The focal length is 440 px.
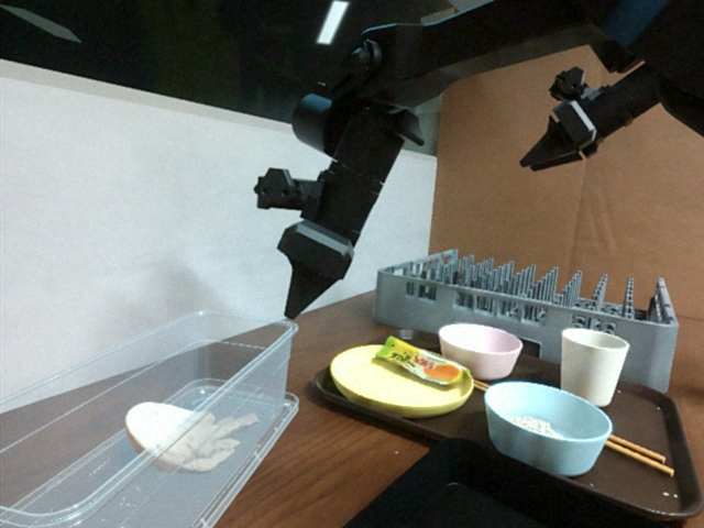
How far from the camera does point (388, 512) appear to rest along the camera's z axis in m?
0.326

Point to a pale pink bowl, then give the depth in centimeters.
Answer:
(493, 363), 60.2 centimeters

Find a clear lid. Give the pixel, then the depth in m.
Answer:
(242,475), 0.377 m

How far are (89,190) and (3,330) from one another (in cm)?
17.4

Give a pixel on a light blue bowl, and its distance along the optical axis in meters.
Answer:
(593, 422), 0.455 meters

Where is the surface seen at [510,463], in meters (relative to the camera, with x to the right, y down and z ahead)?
(0.137, 0.172, 0.376)

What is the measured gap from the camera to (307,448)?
1.455 ft

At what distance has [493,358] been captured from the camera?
0.598m

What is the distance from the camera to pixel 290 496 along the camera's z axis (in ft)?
1.228

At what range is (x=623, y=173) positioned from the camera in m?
1.086

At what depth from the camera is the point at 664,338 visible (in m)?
0.613

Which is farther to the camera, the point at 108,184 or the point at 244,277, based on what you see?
the point at 244,277

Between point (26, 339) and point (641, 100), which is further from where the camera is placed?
point (641, 100)

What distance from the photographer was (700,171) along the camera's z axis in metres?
1.002

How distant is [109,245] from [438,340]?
51.9cm

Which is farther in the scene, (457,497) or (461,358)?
(461,358)

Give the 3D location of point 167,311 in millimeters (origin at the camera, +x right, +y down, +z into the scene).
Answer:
(-263, 68, 624)

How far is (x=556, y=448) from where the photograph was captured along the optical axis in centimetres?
39.5

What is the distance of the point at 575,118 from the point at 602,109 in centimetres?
7.3

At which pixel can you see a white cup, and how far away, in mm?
[583, 367], 548 mm

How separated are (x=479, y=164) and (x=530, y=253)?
298mm

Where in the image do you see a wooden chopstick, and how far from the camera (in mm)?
(645, 461), 441 mm
